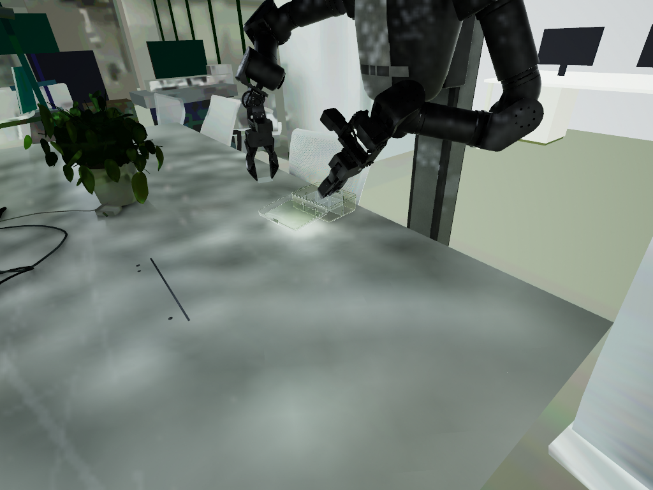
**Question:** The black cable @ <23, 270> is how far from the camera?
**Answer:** 29.9in.

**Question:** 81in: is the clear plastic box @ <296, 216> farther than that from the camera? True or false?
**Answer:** False.

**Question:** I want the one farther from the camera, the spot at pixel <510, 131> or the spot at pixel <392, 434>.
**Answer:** The spot at pixel <510, 131>.

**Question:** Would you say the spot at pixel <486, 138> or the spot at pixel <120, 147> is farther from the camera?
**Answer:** The spot at pixel <120, 147>.

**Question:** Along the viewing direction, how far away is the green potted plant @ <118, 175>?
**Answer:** 39.8in.

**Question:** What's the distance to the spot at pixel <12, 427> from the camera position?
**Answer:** 18.4in.

